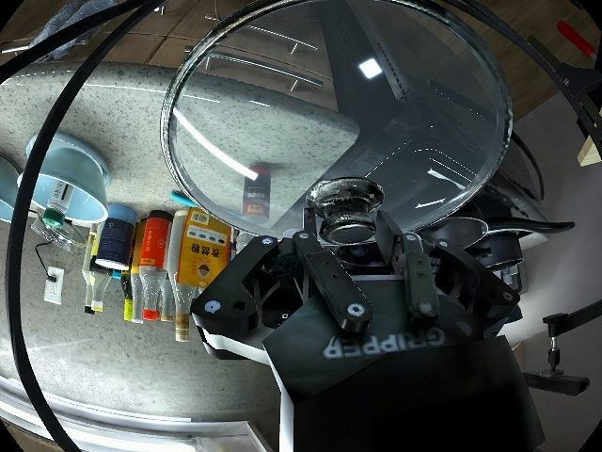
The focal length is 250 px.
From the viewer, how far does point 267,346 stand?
0.07 meters

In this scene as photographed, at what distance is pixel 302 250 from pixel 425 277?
0.06 m

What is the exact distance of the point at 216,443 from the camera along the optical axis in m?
0.50

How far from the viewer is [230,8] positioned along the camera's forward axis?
1.216 ft

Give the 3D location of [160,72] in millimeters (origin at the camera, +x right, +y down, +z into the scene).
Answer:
(-157, -171, 207)

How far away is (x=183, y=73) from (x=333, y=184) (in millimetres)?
108

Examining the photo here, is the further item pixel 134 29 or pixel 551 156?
pixel 551 156

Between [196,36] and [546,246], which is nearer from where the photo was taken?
[196,36]

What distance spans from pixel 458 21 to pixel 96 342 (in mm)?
908

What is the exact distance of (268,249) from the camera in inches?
4.47

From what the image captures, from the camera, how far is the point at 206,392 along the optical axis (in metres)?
0.58

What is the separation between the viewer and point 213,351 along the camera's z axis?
0.277ft

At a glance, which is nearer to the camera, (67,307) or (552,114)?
(67,307)

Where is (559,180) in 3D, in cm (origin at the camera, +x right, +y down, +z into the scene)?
(157.9, -27.9, 88.9)

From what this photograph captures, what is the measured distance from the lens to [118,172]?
1.162 feet

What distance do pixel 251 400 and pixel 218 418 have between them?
12.4cm

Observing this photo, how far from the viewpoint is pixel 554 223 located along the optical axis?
0.775ft
